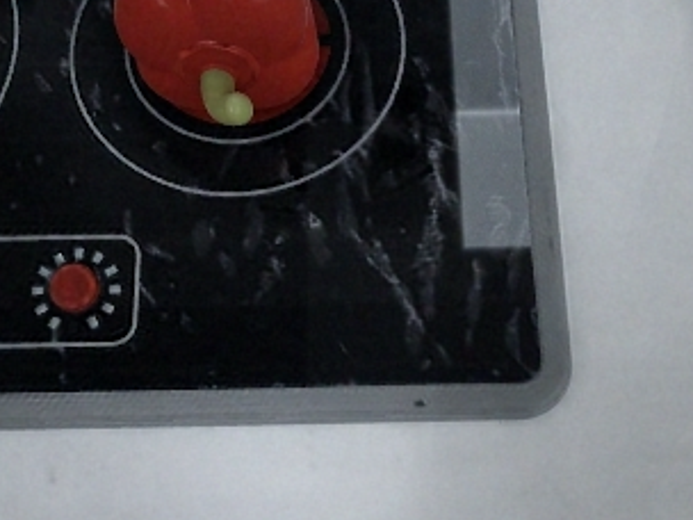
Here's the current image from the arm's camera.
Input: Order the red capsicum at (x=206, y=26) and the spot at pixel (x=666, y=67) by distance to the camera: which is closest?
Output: The red capsicum at (x=206, y=26).
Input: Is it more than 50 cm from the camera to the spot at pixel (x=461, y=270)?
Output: No.
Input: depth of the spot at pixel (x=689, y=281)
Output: 22.6 cm.
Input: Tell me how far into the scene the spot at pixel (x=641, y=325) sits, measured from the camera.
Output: 22.2 cm.
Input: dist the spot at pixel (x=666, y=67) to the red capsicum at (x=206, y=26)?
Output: 12.6 cm.
